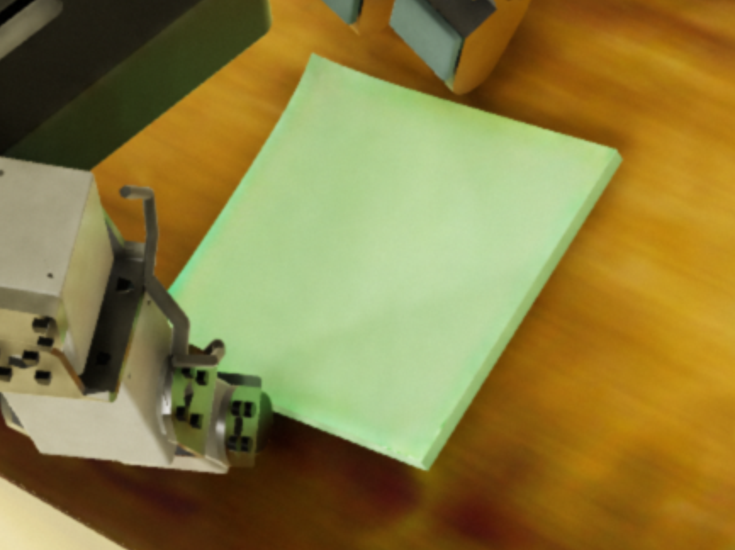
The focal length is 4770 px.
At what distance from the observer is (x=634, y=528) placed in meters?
1.09

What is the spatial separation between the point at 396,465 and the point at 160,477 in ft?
0.21

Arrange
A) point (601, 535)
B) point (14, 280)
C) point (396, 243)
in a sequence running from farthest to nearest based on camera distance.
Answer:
point (396, 243)
point (601, 535)
point (14, 280)

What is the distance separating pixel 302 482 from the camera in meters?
1.14

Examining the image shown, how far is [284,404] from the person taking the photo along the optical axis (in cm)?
114.7

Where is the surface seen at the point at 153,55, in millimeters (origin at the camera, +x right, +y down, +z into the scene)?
(-47, -48, 1042)

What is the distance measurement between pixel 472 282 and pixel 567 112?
5.4 cm

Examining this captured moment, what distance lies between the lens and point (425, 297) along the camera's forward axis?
1148 mm

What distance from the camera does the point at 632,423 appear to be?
1106 millimetres

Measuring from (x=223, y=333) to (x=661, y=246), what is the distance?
11.3 cm

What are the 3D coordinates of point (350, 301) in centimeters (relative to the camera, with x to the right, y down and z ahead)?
(-0.4, 0.6, 115.7)

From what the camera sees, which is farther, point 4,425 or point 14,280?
point 4,425

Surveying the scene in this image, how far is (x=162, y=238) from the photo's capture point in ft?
3.94

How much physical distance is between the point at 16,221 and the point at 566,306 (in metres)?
0.18

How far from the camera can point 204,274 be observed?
46.55 inches

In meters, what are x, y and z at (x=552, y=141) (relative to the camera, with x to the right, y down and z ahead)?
(0.045, -0.032, 1.161)

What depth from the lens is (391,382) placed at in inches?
44.76

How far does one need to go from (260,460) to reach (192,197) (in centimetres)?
9.0

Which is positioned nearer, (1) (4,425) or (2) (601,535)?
(2) (601,535)

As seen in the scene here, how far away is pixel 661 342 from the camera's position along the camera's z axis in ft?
3.66

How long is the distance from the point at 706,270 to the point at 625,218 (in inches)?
1.17

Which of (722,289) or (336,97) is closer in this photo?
(722,289)

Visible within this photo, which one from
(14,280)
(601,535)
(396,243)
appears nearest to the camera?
(14,280)
